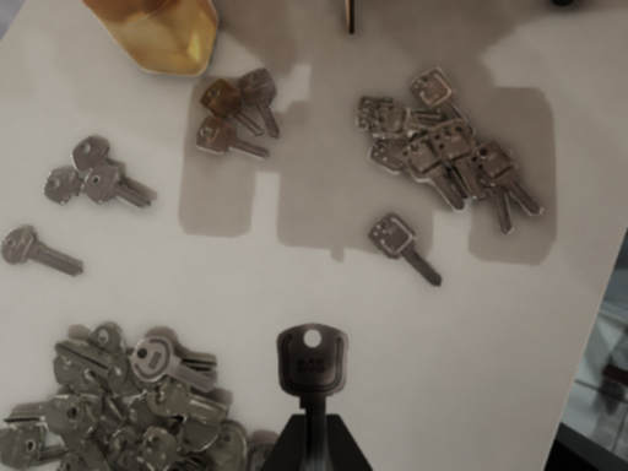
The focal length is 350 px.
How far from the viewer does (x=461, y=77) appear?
0.199 metres

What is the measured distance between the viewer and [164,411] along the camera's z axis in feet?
0.589

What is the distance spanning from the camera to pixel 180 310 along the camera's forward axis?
194 mm

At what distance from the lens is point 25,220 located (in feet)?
0.705

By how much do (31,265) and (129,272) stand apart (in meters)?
0.063

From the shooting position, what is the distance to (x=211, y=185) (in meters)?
0.205

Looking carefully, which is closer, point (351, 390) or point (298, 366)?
point (298, 366)

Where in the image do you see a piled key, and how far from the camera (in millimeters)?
(415, 164), 189 millimeters

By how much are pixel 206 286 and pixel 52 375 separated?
10.0cm

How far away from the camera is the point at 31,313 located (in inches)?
8.03

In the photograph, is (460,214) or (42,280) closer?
(460,214)

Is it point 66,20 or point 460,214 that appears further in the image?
point 66,20

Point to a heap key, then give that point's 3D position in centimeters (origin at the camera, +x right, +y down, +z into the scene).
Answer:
(112, 347), at (-11.1, 6.2, 19.2)

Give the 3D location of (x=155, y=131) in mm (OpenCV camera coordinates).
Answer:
(-98, -64, 215)

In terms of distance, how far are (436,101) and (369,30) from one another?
6.2 centimetres

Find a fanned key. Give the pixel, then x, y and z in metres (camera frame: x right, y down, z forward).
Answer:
[228,99], at (-0.051, -0.082, 0.211)

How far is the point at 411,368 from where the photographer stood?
176 millimetres

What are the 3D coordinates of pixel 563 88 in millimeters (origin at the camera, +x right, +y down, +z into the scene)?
(137, -80, 192)

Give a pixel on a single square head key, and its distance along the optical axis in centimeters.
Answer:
(384, 239), 18.6 centimeters

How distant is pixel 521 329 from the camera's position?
173 mm

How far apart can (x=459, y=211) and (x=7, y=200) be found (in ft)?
0.884
